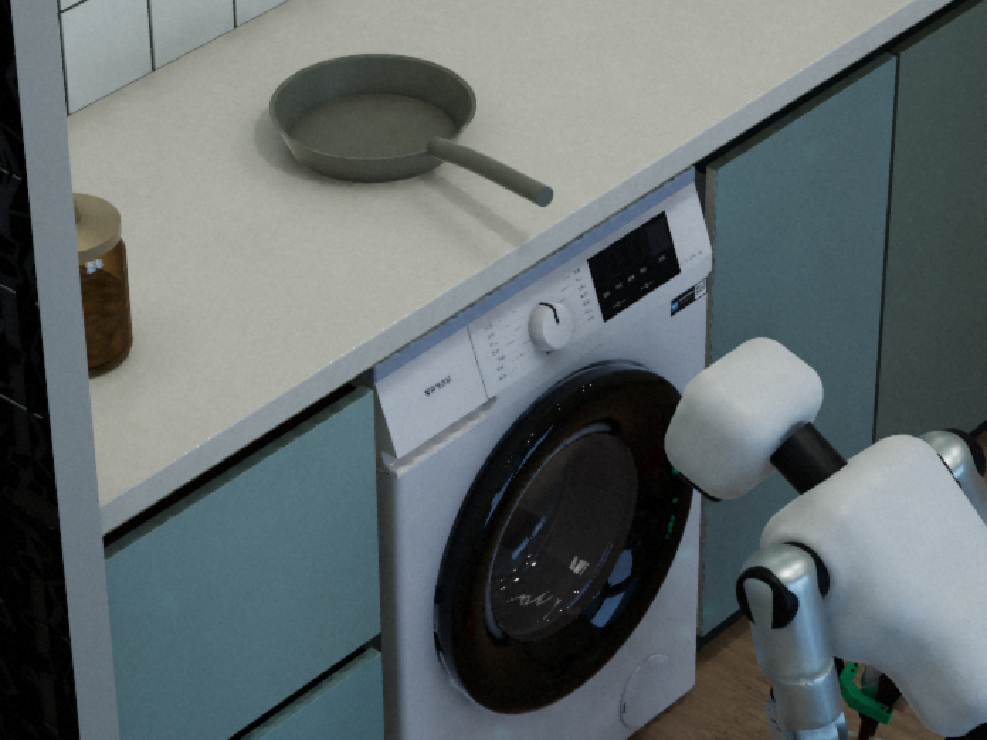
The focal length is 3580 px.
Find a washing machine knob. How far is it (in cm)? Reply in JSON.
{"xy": [558, 321], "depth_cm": 435.2}
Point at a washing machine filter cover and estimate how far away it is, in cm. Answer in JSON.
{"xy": [638, 709], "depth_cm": 487.7}
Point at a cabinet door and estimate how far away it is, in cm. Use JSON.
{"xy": [942, 206], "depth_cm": 504.1}
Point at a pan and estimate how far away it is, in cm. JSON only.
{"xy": [329, 136], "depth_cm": 443.3}
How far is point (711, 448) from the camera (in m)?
4.213
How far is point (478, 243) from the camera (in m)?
4.239
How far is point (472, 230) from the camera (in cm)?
426.2
